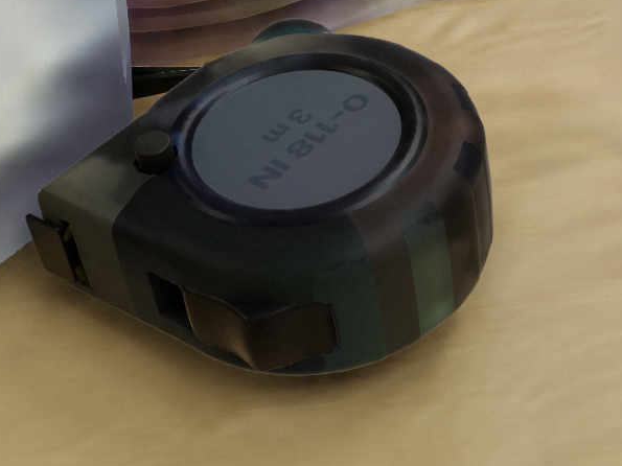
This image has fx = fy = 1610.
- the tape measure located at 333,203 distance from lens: 24 cm
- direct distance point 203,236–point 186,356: 3 cm
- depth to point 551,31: 32 cm
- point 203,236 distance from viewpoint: 24 cm
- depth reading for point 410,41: 33 cm
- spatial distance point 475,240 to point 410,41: 8 cm
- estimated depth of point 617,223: 29 cm
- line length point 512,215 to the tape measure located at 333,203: 6 cm
